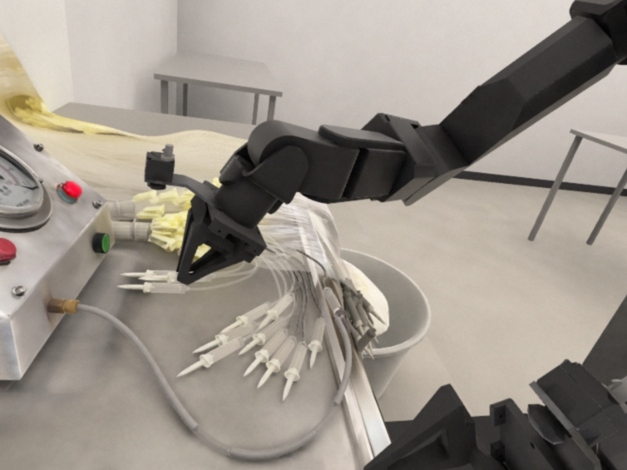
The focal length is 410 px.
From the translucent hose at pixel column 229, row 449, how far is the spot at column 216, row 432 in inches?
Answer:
1.0 inches.
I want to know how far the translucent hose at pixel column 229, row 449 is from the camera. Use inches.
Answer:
13.0 inches.
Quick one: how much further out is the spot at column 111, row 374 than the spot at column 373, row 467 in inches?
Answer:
4.7 inches.
